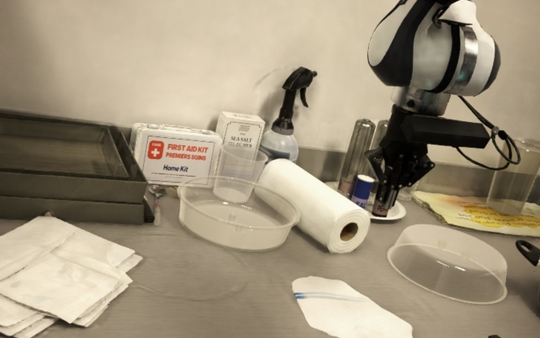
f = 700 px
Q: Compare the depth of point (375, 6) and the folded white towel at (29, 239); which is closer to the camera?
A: The folded white towel at (29, 239)
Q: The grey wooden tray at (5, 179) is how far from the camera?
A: 1.22 meters
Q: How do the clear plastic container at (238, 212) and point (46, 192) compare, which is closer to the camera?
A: Point (46, 192)
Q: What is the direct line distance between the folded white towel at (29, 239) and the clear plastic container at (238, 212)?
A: 0.48 meters
